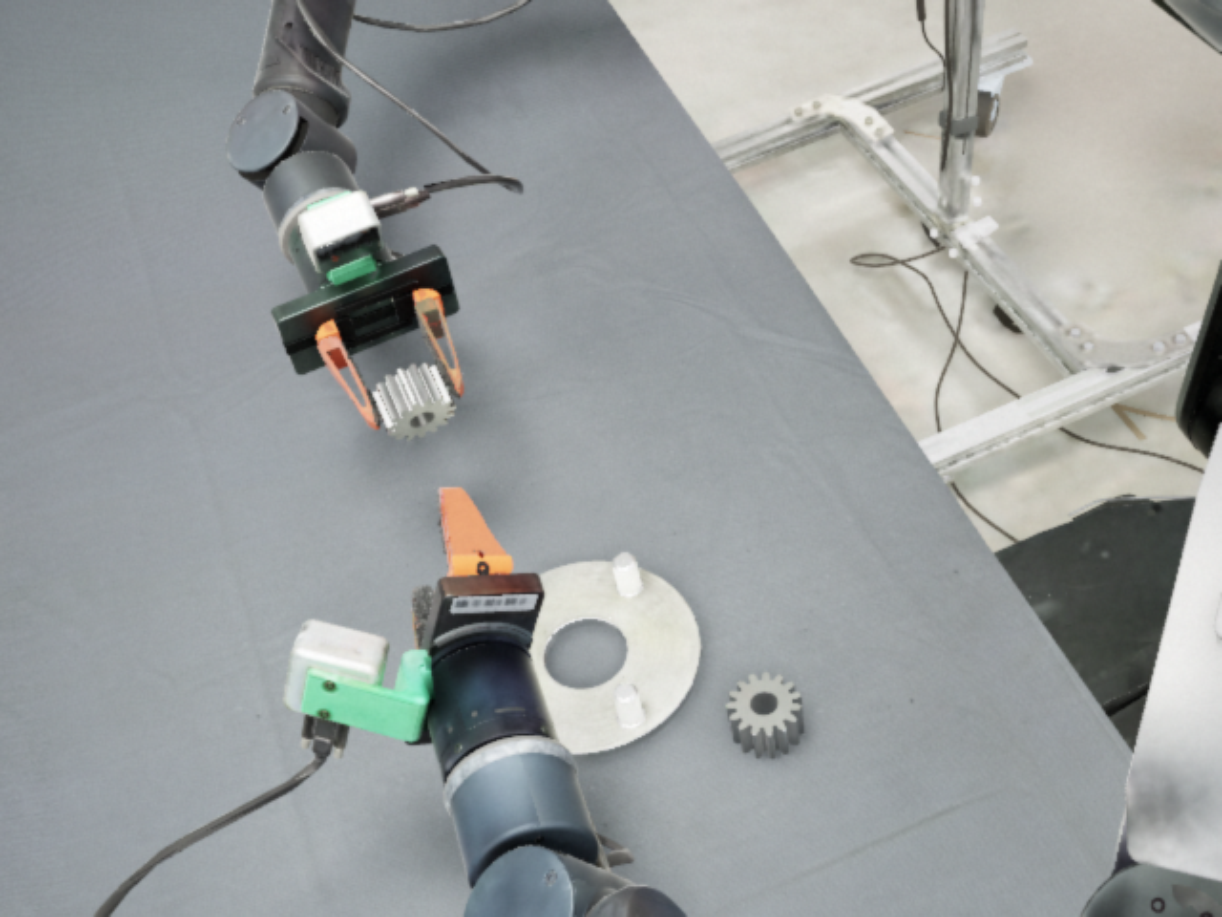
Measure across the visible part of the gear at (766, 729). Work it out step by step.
Physical size ≈ 4.3 cm
Opposite edges: (761, 680), (770, 758)
Size in pixels = √((770 - 761)² + (758 - 680)²) = 79 px
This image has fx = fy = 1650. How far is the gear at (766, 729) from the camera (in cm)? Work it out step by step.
Depth = focal length · physical size / size in pixels = 1650 · 4.3 / 79 = 89.8 cm
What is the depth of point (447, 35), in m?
1.448
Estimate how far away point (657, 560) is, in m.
1.031
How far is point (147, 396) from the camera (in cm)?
120.0
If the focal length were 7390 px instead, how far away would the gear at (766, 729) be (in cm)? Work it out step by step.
Depth = focal length · physical size / size in pixels = 7390 · 4.3 / 79 = 402.2 cm
